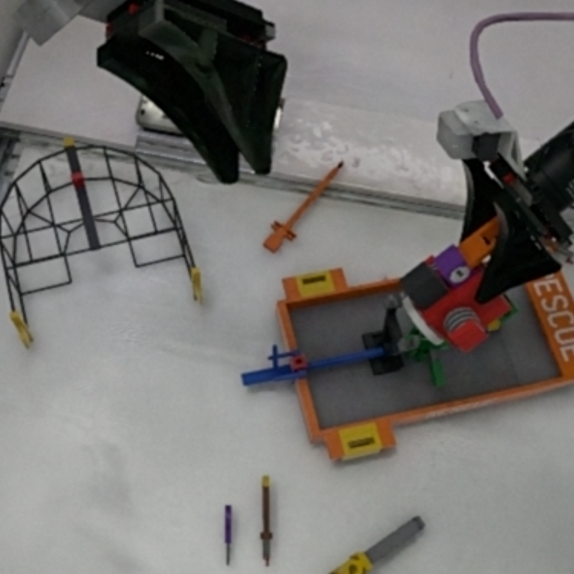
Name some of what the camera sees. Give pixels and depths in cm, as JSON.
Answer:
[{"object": "orange rod", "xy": [270, 242], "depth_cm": 100.2}, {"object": "cage", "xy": [78, 176], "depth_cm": 92.4}, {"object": "engine", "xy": [449, 306], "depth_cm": 69.1}]

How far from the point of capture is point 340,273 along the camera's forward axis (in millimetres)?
960

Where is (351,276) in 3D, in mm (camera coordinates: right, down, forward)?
(87, -14, 1001)

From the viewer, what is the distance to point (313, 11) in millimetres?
1209

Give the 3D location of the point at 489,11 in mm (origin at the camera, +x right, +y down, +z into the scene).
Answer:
(329, -448, 1240)

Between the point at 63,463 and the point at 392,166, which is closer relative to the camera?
the point at 63,463

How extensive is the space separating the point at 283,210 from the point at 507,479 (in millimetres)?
466

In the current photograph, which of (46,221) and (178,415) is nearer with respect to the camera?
(178,415)

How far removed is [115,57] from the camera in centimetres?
47.9

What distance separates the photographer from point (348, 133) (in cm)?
110.5

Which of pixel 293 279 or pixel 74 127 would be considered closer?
pixel 293 279

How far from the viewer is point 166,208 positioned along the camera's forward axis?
1.019 metres

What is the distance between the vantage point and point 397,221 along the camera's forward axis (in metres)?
1.047

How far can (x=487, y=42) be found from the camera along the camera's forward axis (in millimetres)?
1209

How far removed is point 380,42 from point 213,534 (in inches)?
31.51

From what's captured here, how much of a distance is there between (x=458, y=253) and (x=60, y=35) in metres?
0.776

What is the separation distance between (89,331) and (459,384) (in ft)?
1.579

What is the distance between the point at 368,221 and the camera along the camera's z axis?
1.043 metres
